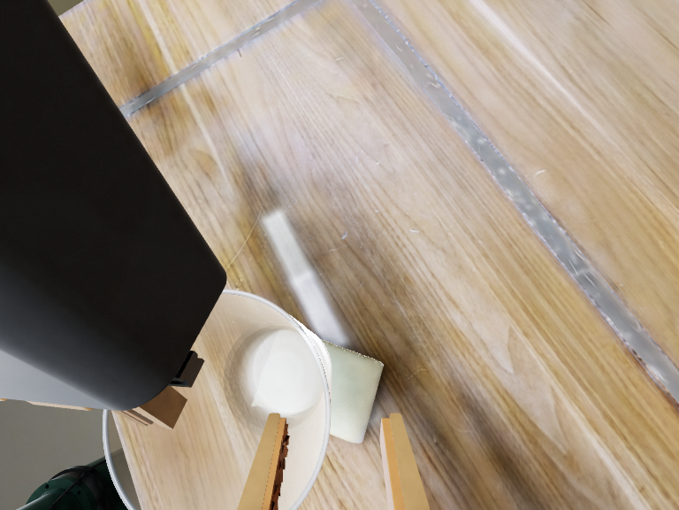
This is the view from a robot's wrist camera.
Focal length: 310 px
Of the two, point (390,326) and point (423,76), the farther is point (423,76).
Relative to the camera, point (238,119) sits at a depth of 371 mm.
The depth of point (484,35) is 342 mm.
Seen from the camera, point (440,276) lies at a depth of 298 mm.
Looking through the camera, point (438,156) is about 323 mm away.
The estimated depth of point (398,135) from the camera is 334 mm.
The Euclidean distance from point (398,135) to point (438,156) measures 48 mm.
